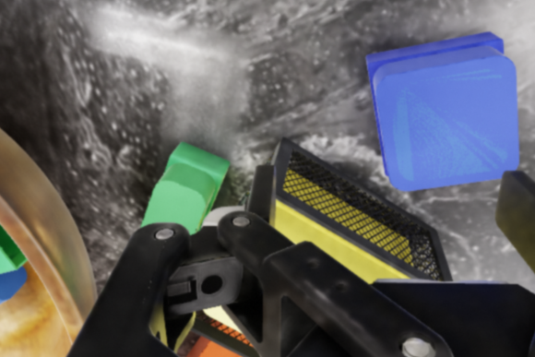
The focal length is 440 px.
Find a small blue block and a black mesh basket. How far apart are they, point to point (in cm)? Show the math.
Small blue block: pixel (457, 120), depth ≈ 20.1 cm
Black mesh basket: pixel (303, 208), depth ≈ 20.2 cm
Difference across the image ≈ 8.0 cm
Depth difference = 20.2 − 20.1 = 0.1 cm
Total distance = √(difference across the image² + depth difference²) = √(8.0² + 0.1²) = 8.0 cm
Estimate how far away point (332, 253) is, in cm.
21.8
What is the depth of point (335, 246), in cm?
22.4
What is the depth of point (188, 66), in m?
0.242
